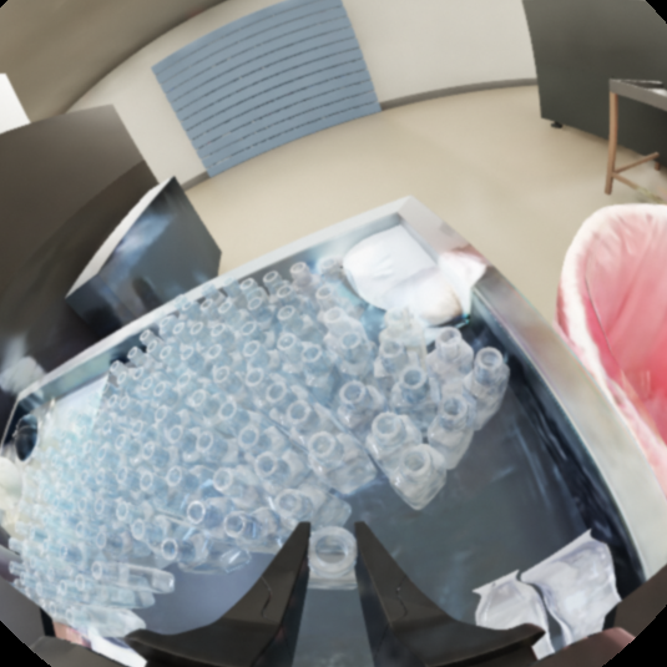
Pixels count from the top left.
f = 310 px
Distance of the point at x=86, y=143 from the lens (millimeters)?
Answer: Around 945 millimeters
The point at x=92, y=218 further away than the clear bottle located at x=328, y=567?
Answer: Yes
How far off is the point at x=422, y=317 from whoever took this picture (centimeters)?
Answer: Around 29.2 centimeters
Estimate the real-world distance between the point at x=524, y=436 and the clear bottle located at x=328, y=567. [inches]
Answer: Around 7.8 inches
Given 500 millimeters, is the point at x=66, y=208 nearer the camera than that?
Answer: No
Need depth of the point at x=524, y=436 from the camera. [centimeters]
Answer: Around 20.6 centimeters
